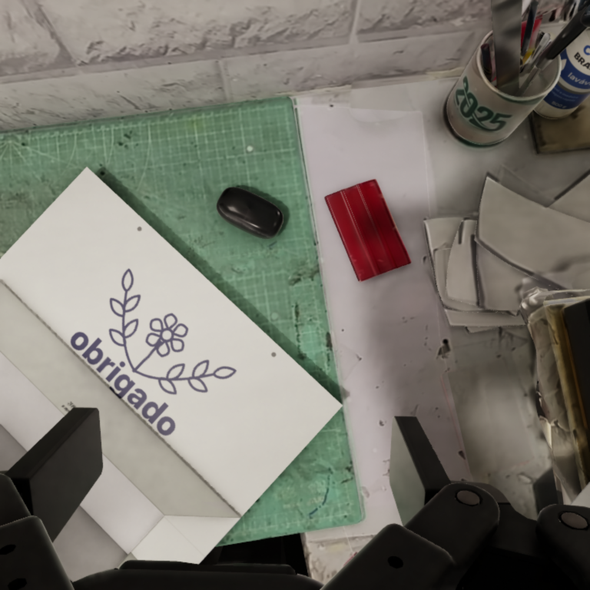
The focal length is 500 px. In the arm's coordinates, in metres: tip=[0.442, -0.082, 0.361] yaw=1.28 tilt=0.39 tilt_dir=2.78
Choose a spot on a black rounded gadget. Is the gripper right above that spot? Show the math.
Black rounded gadget: pixel (241, 201)
Spot straight below the gripper: (271, 392)
Error right in the image: about -0.037 m
Error up in the image: about 0.194 m
Image right, in the arm's axes = (cos(yaw), sin(yaw)) = (cos(1.28), sin(1.28)) = (0.287, 0.958)
Image up, in the arm's axes = (-sin(yaw), cos(yaw)) = (-0.958, 0.287)
Move = error right * image right + error up * image up = -0.037 * (0.287, 0.958) + 0.194 * (-0.958, 0.287) = (-0.196, 0.020) m
New position = tip + move = (0.442, -0.082) + (-0.196, 0.020) = (0.246, -0.062) m
Distance to move = sqrt((-0.196)^2 + 0.020^2) = 0.197 m
Lined up (within 0.02 m)? 0.197 >= 0.02, so no
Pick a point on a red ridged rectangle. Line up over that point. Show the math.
Red ridged rectangle: pixel (376, 236)
Spot straight below the gripper: (271, 392)
Error right in the image: about 0.109 m
Error up in the image: about 0.169 m
Image right, in the arm's axes = (cos(yaw), sin(yaw)) = (cos(1.28), sin(1.28)) = (0.287, 0.958)
Image up, in the arm's axes = (-sin(yaw), cos(yaw)) = (-0.958, 0.287)
Move = error right * image right + error up * image up = 0.109 * (0.287, 0.958) + 0.169 * (-0.958, 0.287) = (-0.131, 0.153) m
New position = tip + move = (0.442, -0.082) + (-0.131, 0.153) = (0.311, 0.071) m
Distance to move = sqrt((-0.131)^2 + 0.153^2) = 0.201 m
Lined up to begin with (within 0.02 m)? 0.201 >= 0.02, so no
